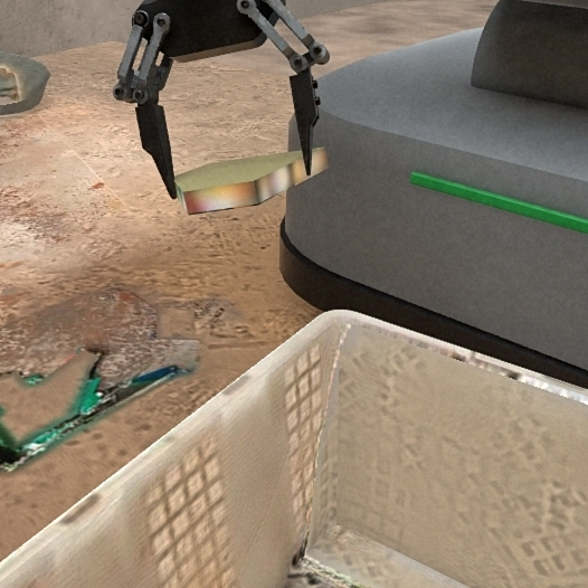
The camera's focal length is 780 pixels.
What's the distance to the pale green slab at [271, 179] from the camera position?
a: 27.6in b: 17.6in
b
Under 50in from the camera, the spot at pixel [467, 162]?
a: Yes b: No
a
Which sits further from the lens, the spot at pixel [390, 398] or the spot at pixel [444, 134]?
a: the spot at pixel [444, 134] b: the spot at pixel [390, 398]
a
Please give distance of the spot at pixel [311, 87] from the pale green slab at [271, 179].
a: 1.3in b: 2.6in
b
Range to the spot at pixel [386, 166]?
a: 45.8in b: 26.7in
b
